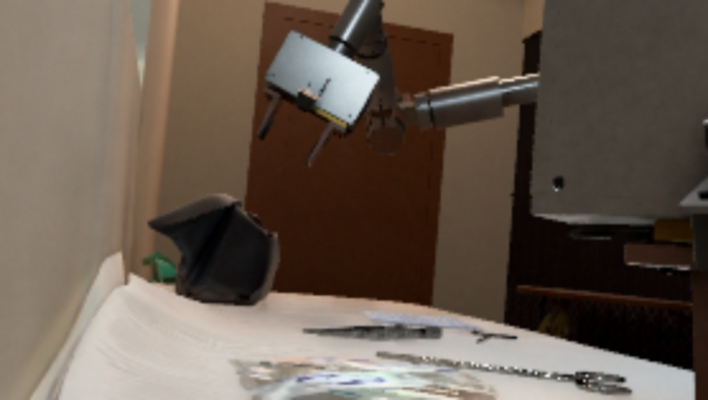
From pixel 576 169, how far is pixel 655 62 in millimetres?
40

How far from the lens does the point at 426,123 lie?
4.254 feet

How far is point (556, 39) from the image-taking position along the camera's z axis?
241 millimetres

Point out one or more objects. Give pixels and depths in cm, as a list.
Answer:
- black pouch (233, 235): 84.5 cm
- long steel clamp (584, 385): 41.8 cm
- long flat packet (314, 383): 32.3 cm
- steel tweezers (393, 337): 60.7 cm

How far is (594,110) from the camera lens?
0.229 metres

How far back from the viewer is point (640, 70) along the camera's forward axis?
0.725 ft

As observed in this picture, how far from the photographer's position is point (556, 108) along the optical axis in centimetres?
23.8

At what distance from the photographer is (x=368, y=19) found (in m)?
1.040

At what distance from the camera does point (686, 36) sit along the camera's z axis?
0.699 feet

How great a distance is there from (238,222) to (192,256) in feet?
0.226

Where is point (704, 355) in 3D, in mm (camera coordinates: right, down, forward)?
(101, 45, 206)

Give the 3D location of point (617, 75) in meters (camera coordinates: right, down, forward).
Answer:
(0.082, -0.039, 0.226)

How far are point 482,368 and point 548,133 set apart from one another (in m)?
0.261

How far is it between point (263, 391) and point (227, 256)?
1.743 feet

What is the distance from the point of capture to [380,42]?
3.747 ft
